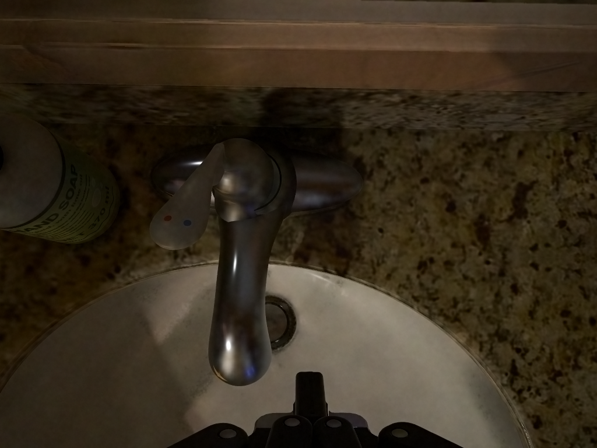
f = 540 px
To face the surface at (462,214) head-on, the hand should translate 12.1 centimeters right and 4.2 centimeters up.
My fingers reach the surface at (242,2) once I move 3.2 centimeters left, 16.5 centimeters up and 9.3 centimeters forward.
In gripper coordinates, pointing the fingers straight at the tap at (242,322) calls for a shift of 3.7 centimeters left and 1.0 centimeters down.
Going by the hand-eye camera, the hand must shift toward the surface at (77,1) up.
